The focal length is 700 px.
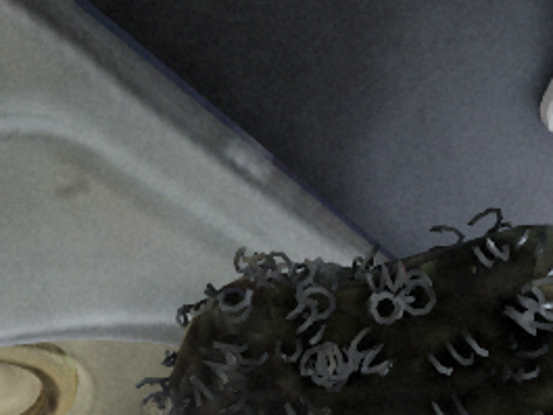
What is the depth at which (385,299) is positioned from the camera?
77 millimetres

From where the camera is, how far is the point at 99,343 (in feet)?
1.27

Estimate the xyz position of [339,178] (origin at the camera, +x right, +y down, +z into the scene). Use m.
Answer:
(0.014, -0.006, 0.147)

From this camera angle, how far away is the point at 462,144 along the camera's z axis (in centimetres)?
15.0

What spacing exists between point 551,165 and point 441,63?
0.147 feet

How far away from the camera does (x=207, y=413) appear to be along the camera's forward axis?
0.294 feet

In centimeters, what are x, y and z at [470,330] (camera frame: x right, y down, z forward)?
(2.2, 1.4, 7.6)

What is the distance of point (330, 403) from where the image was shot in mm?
81

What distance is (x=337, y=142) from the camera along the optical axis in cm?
14.1

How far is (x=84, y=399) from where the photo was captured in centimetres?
41.4

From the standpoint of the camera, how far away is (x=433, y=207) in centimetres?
15.9

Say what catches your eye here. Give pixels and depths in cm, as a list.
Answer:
- dark grey scourer (410, 386): 7.8 cm
